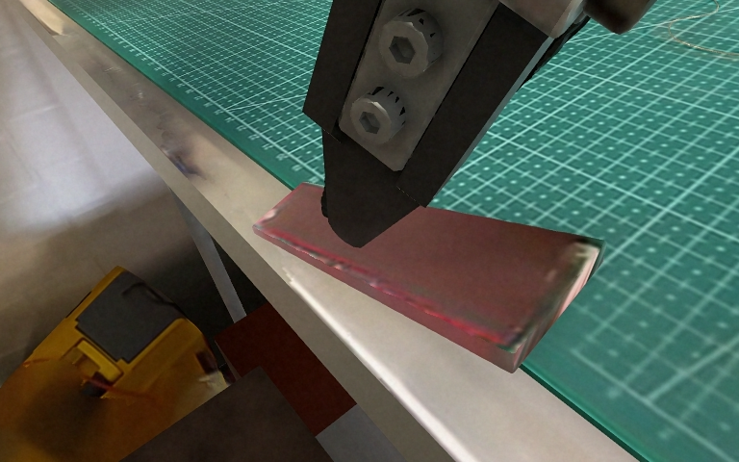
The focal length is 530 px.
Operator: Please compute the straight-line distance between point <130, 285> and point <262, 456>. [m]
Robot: Measured in 3D, the distance from point <130, 285> to point <262, 456> is 0.434 meters.
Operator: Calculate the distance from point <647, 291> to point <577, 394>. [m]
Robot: Point <647, 291> and point <577, 394> are 0.031 meters apart.
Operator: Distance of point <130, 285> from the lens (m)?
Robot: The estimated depth of point <130, 285> from the camera is 0.778 meters.
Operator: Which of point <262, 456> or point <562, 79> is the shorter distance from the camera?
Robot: When point <262, 456> and point <562, 79> are compared by distance to the camera, the closer is point <562, 79>.
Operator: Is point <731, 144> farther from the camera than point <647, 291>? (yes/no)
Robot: Yes
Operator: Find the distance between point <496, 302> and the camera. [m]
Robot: From the lens, point <496, 302> is about 0.107 meters away.
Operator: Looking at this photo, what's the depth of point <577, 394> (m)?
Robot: In camera coordinates, point <577, 394> has a depth of 0.097 meters.
